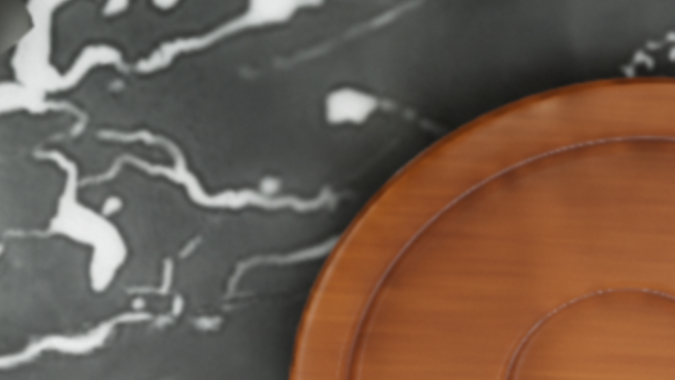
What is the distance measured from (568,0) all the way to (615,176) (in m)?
0.03

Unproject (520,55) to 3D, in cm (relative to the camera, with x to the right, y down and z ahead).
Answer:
(2.9, -2.1, 19.3)

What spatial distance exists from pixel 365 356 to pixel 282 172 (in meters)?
0.03

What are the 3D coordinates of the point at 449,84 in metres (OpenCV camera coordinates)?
(0.018, -0.017, 0.195)

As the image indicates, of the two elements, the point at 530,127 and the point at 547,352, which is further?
the point at 547,352

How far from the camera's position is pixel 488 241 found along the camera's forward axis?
0.646 ft

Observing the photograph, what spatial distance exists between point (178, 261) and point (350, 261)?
0.03 meters

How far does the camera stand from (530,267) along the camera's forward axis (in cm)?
19.8

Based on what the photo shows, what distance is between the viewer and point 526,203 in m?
0.20

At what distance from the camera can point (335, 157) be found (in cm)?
19.9

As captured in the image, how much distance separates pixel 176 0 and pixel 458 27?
44mm

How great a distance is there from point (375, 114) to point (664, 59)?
1.82 inches

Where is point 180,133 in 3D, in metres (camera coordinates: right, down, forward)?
(-0.025, -0.009, 0.198)

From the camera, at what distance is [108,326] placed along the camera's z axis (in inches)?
8.26

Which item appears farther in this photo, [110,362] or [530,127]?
[110,362]

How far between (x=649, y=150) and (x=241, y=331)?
0.07 metres

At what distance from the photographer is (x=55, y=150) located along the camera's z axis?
0.654ft

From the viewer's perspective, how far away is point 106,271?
0.677ft

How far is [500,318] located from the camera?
202 mm

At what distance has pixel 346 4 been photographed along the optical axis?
0.626 ft
